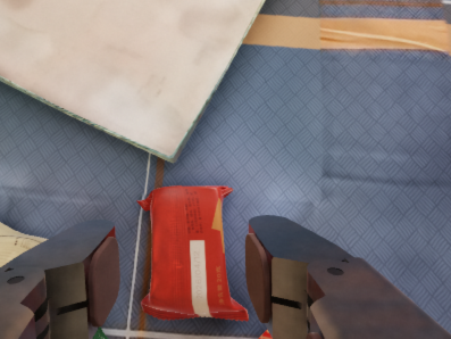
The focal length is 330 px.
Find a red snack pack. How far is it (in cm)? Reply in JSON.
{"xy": [202, 290], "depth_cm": 18.4}
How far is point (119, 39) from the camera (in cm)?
24.5
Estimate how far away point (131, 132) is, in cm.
22.6
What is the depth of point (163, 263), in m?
0.188
